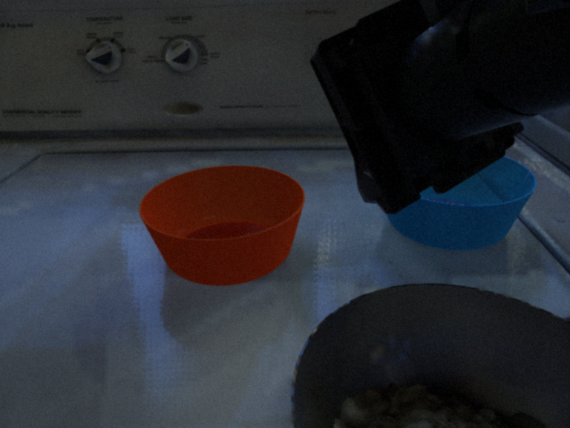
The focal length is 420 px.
(1) How far from the camera would you say the small washer knob at pixel (104, 59) is (mm)? Just the number.
Solution: 519
(2) How long would a straight line from the orange bowl at pixel (249, 211) to point (481, 128) be (mm)? Just the number.
Solution: 221
(3) Point (413, 127) closer than 100 millimetres to the lens? Yes or no?
Solution: No.
(4) Checking: how far is point (436, 45) from my camera right now (mm)? Just the number.
Solution: 180
